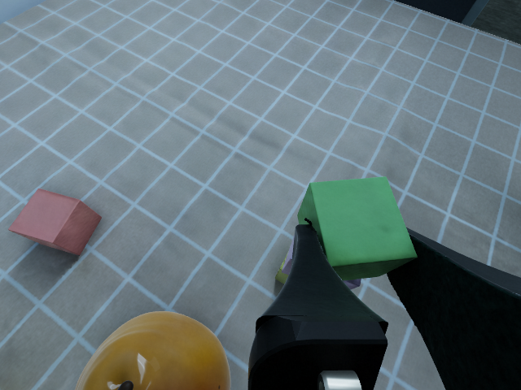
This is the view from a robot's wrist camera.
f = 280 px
Horizontal alignment with the pink cube at [63, 219] requires moving which way, left or right?
[A] right
[B] left

[B] left

Going 20 centimetres along the direction the fingers point: short of the pink cube at [63, 219] still?
[A] Yes
[B] No

[B] No

